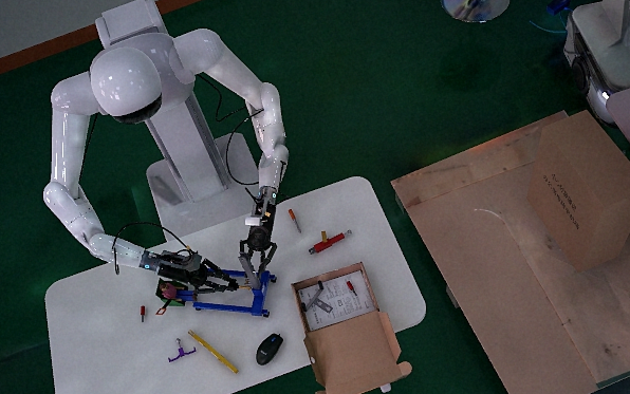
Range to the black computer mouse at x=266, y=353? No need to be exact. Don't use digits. Two hundred twelve centimetres.
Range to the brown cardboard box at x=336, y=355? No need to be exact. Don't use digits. Two hundred nine centimetres.
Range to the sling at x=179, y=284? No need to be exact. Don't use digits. Two hundred thirty centimetres.
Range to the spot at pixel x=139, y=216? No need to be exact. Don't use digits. Three hundred forty-four centimetres.
